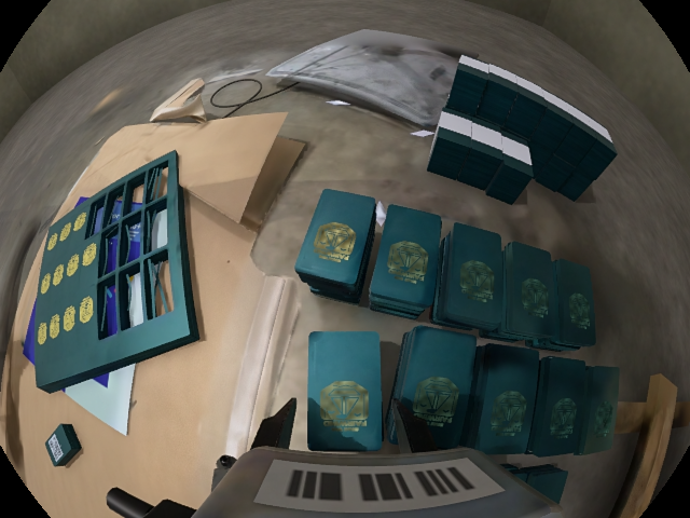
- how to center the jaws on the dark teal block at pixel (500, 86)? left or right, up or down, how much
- Move the gripper 8.5 in right and 12.4 in up.
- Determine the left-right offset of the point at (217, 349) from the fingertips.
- 5.4 in left to line up with the point at (217, 349).
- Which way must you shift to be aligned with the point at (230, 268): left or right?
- I'm going with left.
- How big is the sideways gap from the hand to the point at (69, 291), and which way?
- It's 16.3 in left.
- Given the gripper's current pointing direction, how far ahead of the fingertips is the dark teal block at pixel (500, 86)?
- Something like 6.1 in.
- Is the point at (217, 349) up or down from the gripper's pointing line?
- To aim directly at the point at (217, 349), the end effector must shift, in its own frame, down.
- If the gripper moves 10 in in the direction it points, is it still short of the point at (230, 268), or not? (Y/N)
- N.
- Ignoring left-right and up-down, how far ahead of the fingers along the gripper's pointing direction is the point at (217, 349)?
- Around 3.8 in forward.
